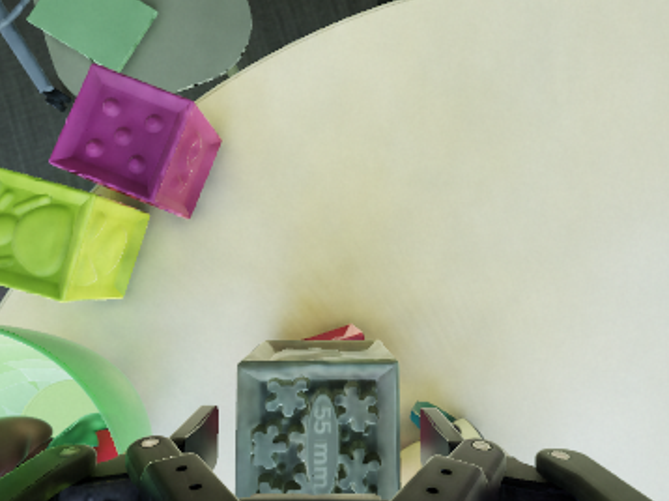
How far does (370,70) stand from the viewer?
254mm

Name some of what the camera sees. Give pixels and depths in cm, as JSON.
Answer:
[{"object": "green rectangular slab", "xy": [88, 30], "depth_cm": 89.0}, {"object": "magenta block", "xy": [142, 126], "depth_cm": 19.6}, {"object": "yellow-green block", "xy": [27, 214], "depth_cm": 18.9}]

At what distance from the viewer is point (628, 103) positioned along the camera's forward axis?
25.7 centimetres

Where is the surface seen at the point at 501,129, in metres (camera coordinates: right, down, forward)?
(0.104, -0.075, 0.253)

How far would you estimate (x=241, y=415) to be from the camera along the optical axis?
5.07 inches

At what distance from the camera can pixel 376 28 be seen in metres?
0.26

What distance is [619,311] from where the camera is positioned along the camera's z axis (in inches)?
9.68

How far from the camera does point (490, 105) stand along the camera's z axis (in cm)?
25.4

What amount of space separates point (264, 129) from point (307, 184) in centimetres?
4.4

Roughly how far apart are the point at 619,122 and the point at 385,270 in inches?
6.86

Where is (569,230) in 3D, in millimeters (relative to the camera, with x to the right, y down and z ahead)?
(144, -12, 249)

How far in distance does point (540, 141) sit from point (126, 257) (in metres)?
0.27

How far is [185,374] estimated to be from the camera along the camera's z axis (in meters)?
0.24

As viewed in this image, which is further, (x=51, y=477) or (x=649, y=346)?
(x=649, y=346)

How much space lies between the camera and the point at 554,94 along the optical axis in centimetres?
25.6

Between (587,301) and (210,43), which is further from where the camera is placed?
(210,43)

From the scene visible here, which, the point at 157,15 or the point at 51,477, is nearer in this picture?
the point at 51,477

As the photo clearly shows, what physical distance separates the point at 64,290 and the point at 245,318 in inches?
3.75
